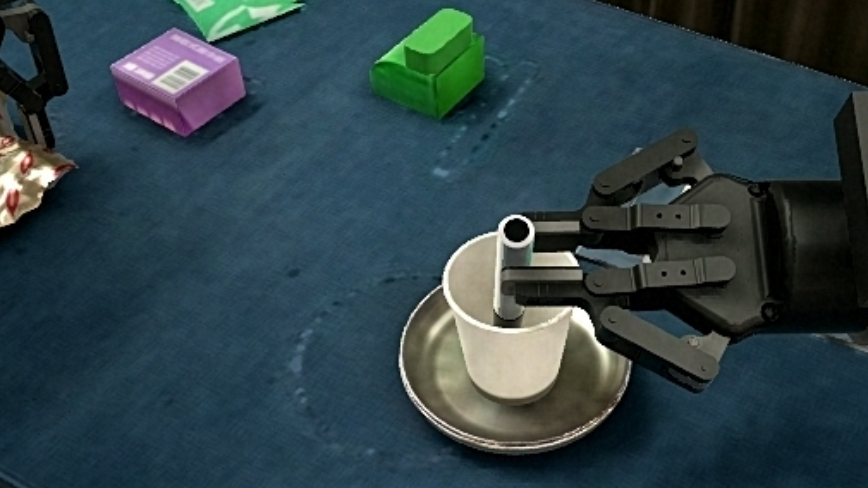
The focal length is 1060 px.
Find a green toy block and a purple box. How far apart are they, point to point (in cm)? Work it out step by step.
Green toy block: pixel (428, 54), depth ≈ 75.7 cm
Purple box: pixel (189, 81), depth ≈ 76.4 cm
Offset across the image ≈ 17.4 cm
Depth offset = 76.4 - 75.7 = 0.7 cm
Straight-line distance = √(offset across the image² + depth offset²) = √(17.4² + 0.7²) = 17.4 cm
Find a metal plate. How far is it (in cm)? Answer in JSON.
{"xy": [499, 449], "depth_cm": 57.9}
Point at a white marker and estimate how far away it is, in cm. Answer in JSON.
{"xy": [518, 225], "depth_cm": 47.2}
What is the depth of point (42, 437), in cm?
59.7
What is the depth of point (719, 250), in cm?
50.1
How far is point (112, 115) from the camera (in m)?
0.791
